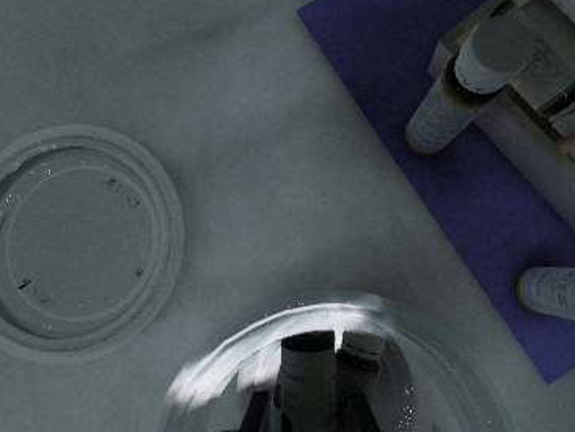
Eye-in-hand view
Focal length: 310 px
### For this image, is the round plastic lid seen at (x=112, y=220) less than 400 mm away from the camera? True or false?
True.

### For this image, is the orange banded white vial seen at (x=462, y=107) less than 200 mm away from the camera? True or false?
True.

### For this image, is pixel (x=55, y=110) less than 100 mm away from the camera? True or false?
False.

